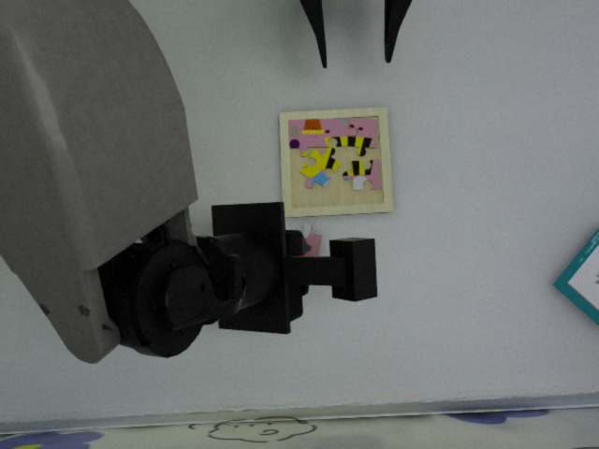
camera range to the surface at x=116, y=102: 247 mm
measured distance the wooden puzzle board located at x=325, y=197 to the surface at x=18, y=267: 304 mm
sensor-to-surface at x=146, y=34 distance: 269 mm
